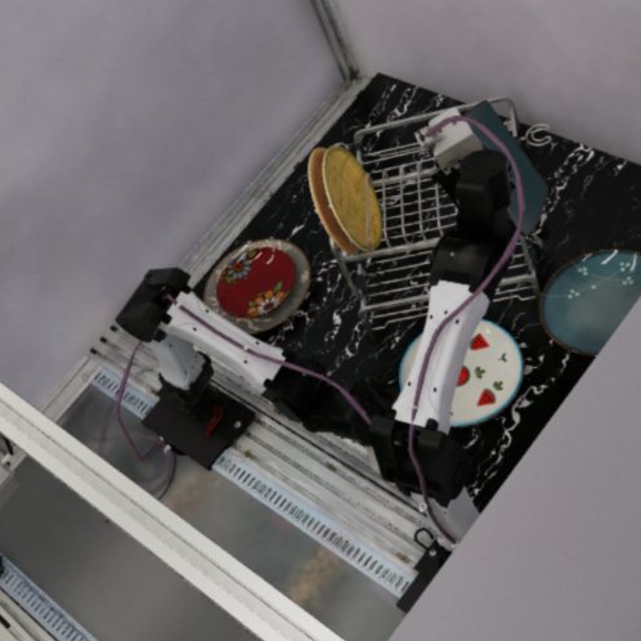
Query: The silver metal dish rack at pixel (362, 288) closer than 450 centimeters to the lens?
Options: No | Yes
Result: Yes
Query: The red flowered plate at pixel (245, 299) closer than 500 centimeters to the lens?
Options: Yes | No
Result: Yes
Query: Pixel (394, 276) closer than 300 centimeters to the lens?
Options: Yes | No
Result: Yes
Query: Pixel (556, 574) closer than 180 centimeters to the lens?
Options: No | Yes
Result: Yes
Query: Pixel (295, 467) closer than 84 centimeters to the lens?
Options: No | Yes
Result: No
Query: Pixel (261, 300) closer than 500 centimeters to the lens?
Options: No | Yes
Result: Yes
